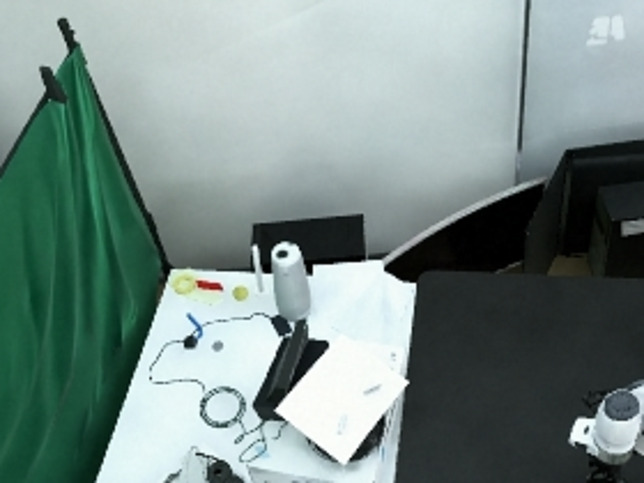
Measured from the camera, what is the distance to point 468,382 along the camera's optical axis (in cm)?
242.3

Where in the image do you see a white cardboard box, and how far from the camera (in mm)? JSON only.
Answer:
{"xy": [316, 477], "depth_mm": 2184}

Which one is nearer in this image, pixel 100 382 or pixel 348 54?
pixel 100 382

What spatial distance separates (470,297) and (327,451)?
2.392 ft

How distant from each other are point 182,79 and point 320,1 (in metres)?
0.55

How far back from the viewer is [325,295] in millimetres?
2720

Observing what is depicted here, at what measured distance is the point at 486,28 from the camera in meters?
2.92

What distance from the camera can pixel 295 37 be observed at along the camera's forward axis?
9.577 feet

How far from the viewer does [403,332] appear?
2.59 m

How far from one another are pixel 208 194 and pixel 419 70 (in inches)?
37.19

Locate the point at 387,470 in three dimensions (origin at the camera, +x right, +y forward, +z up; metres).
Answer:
(0.169, 2.302, -0.593)

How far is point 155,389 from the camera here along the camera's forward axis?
2.56 meters

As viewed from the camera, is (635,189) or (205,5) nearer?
(205,5)

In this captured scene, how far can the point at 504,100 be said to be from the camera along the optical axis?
10.301ft

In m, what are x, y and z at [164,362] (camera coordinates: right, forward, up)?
(-0.468, 2.619, -0.358)

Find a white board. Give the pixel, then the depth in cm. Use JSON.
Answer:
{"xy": [341, 410], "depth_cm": 220.2}

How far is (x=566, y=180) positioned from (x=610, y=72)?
1.362ft

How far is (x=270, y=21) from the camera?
2871 mm
